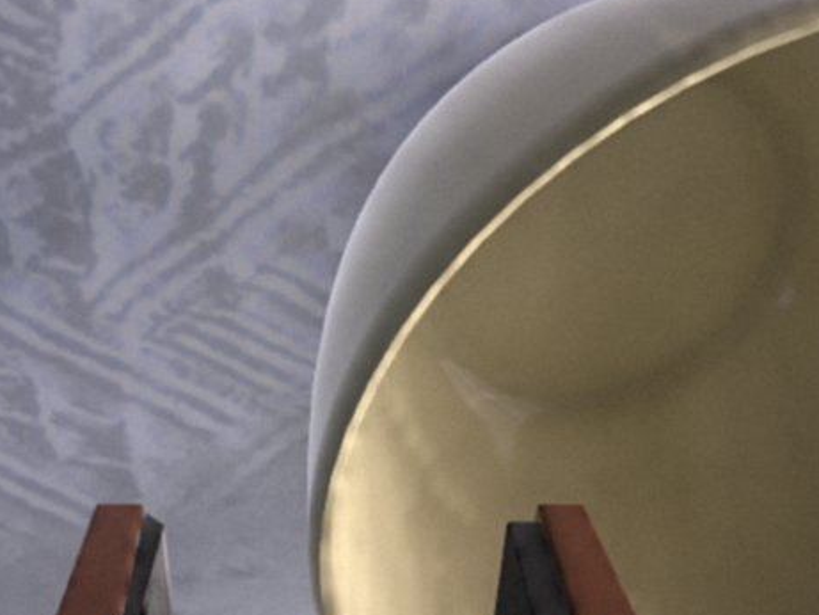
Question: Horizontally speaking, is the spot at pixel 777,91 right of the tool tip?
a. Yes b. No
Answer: a.

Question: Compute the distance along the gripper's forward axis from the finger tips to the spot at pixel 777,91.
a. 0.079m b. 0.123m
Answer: a.

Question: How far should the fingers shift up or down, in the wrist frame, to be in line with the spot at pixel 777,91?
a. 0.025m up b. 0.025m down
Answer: a.

